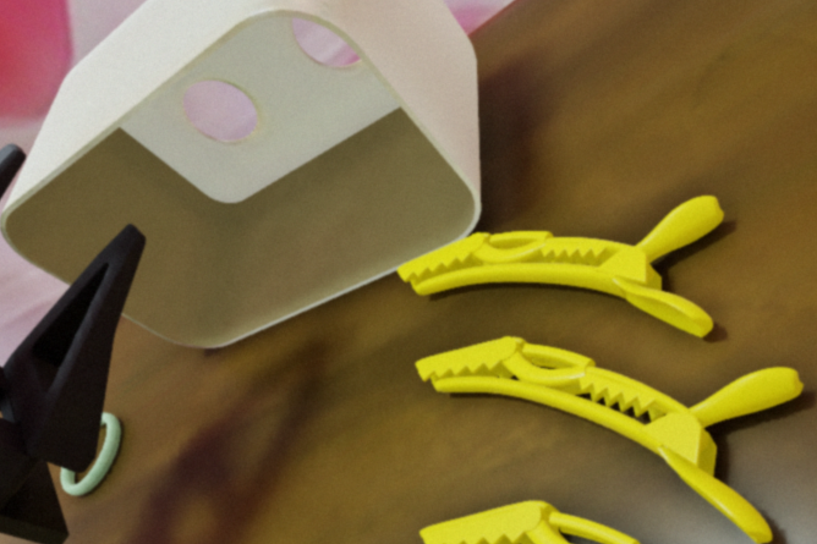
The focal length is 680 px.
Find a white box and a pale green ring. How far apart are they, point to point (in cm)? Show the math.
White box: pixel (378, 154), depth ≈ 31.0 cm
Pale green ring: pixel (102, 471), depth ≈ 33.1 cm
Offset in the image plane ≈ 20.0 cm
Depth offset = 33.1 - 31.0 = 2.1 cm
Total distance = sqrt(offset in the image plane^2 + depth offset^2) = sqrt(20.0^2 + 2.1^2) = 20.1 cm
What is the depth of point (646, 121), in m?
0.224
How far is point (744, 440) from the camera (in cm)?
16.0
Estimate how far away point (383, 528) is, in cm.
21.4
